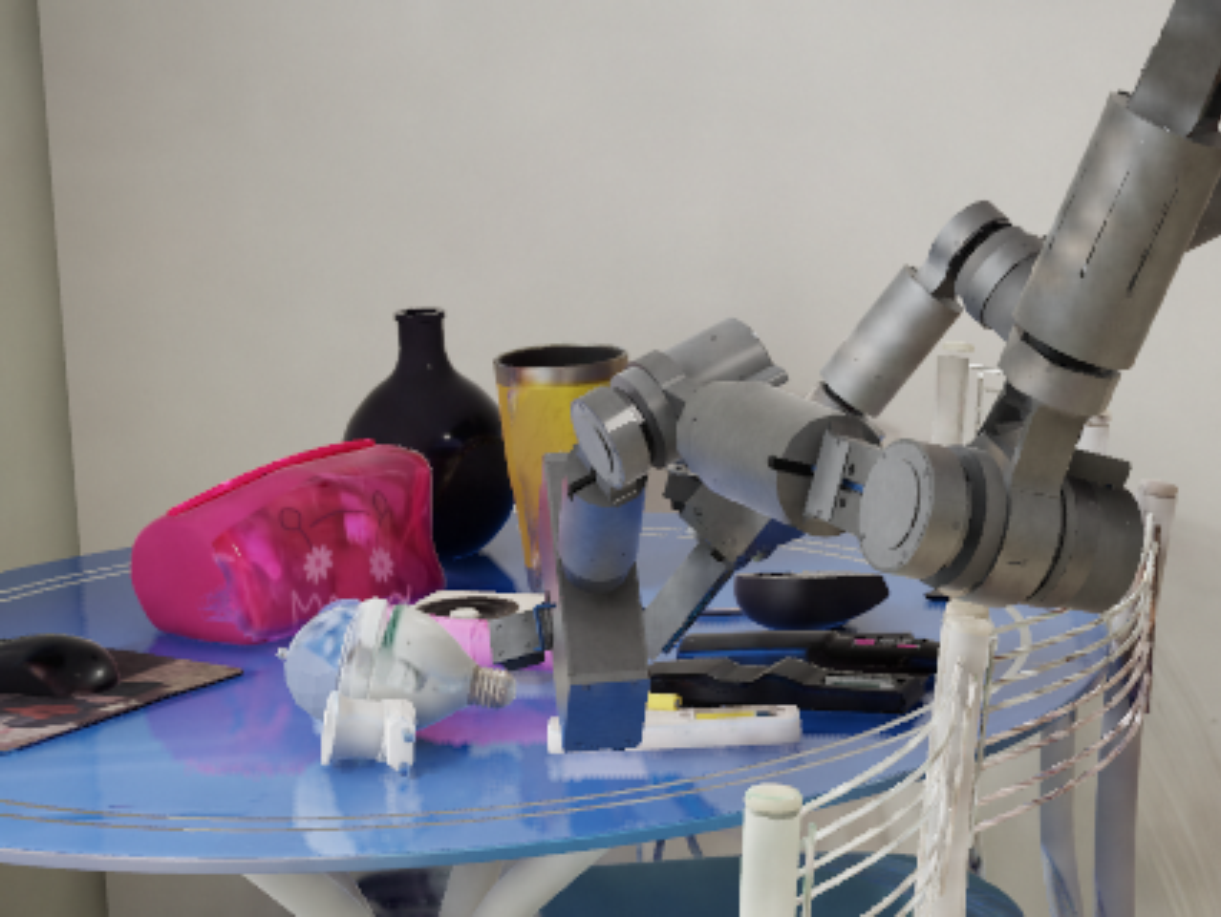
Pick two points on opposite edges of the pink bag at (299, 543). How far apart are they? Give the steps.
Actual span: about 21.2 cm
Opposite edges: (135, 587), (432, 508)
Span in the image = sqrt((432 - 135)^2 + (587 - 508)^2) = 307 px
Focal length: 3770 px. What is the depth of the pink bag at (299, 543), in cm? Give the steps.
Distance = focal length * actual span / span in the image = 3770 * 21.2 / 307 = 260.3 cm
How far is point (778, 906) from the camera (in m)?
1.735
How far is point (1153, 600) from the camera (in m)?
2.377
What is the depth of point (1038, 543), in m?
1.712
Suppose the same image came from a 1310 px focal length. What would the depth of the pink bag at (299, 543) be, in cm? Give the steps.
Distance = focal length * actual span / span in the image = 1310 * 21.2 / 307 = 90.5 cm
